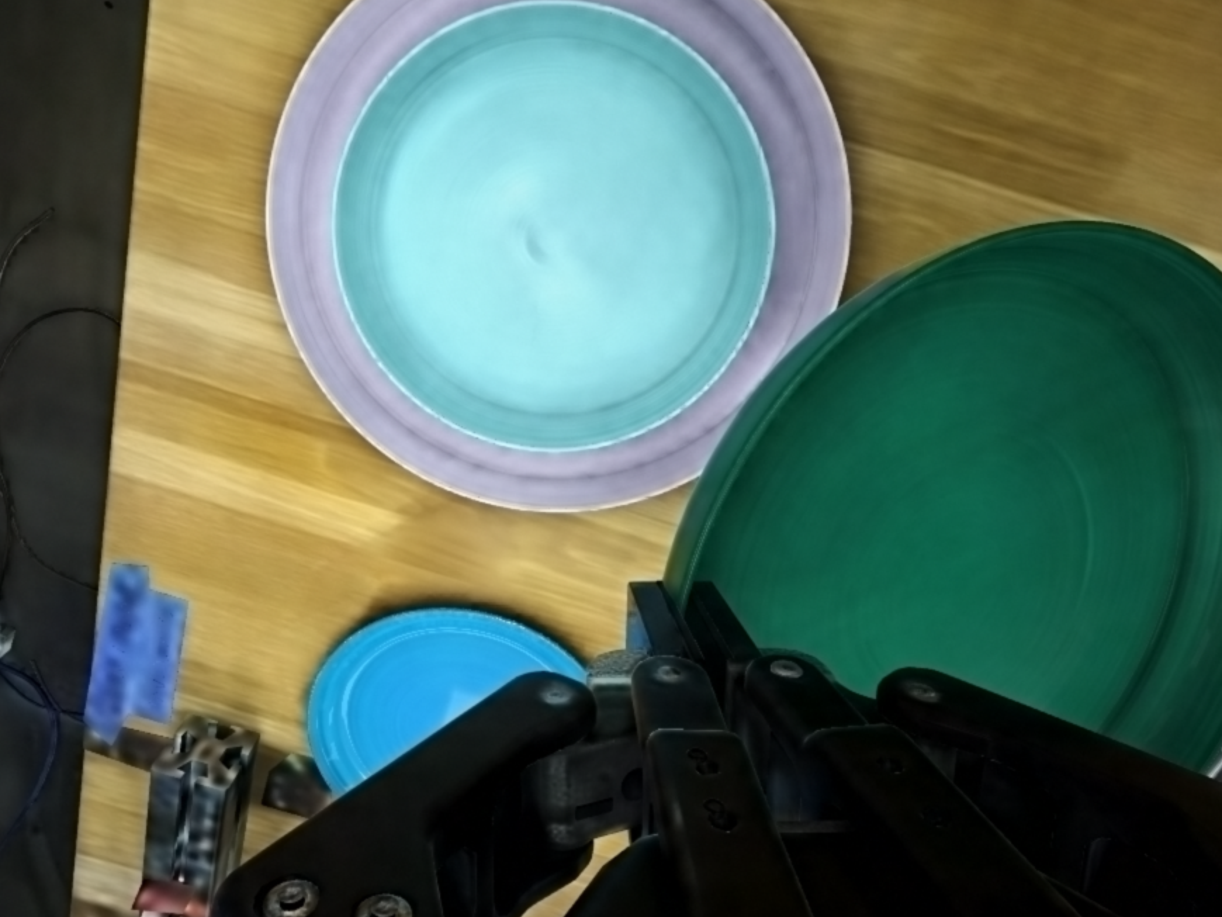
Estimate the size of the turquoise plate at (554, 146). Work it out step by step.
True size ≈ 18.8 cm
Opposite edges: (393, 66), (712, 385)
Size in the image = √((712 - 393)² + (385 - 66)²) = 451 px
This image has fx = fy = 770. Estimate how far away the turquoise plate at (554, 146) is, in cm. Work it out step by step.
Depth = focal length · true size / size in the image = 770 · 18.8 / 451 = 32.1 cm
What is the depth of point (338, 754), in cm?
45.5
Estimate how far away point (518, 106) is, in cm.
32.3
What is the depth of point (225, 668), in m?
0.449
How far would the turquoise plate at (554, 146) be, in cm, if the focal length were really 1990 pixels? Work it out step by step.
Depth = focal length · true size / size in the image = 1990 · 18.8 / 451 = 83.0 cm
